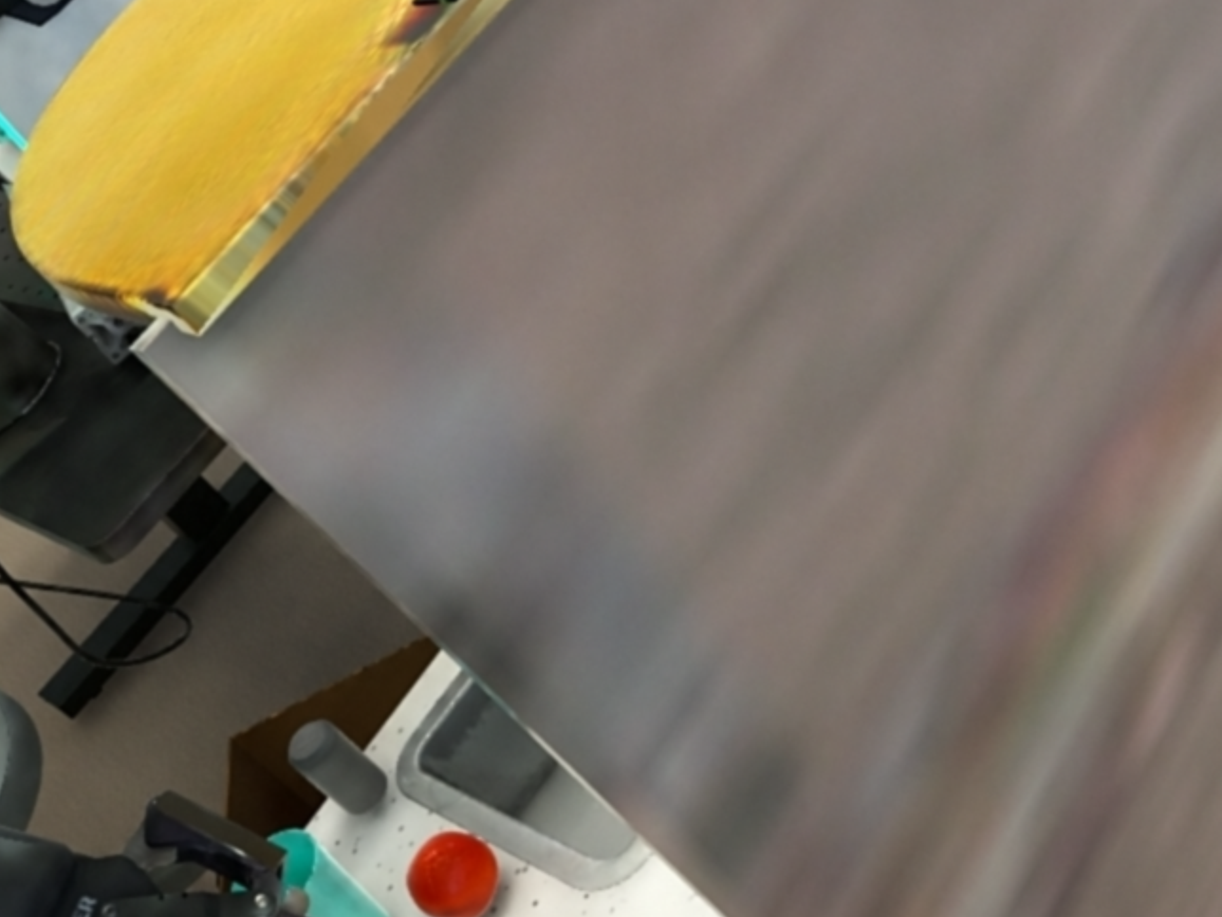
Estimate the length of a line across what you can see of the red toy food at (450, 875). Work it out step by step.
Physical span ≈ 4.1 cm
Endpoints: (413, 857), (493, 897)
Span in the image = √((493 - 413)² + (897 - 857)²) = 89 px
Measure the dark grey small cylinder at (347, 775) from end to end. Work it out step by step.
Physical span ≈ 5.6 cm
Endpoints: (298, 733), (379, 803)
Span in the image = √((379 - 298)² + (803 - 733)²) = 107 px
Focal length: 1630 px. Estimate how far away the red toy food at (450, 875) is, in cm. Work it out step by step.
Depth = focal length · physical span / span in the image = 1630 · 4.1 / 89 = 75.1 cm
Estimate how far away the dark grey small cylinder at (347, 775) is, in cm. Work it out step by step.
Depth = focal length · physical span / span in the image = 1630 · 5.6 / 107 = 85.3 cm
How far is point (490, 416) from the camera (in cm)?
40.1
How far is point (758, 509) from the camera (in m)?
0.476
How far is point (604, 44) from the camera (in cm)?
40.6
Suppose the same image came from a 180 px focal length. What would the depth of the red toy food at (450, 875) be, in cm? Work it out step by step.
Depth = focal length · physical span / span in the image = 180 · 4.1 / 89 = 8.3 cm
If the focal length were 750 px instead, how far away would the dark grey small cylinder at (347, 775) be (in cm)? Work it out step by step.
Depth = focal length · physical span / span in the image = 750 · 5.6 / 107 = 39.3 cm
